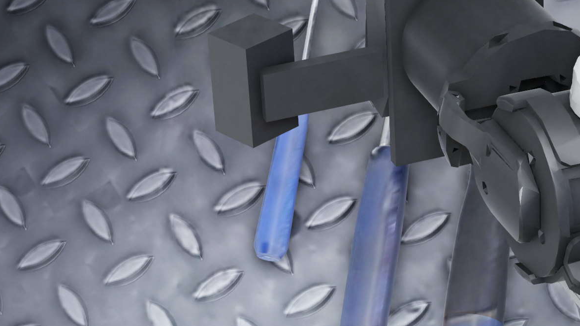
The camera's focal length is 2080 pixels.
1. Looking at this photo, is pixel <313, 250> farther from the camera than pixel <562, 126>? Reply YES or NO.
YES
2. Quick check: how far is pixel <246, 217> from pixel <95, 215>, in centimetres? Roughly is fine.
~8cm
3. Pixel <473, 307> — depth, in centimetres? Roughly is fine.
~97cm
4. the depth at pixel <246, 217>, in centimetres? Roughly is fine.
~104cm
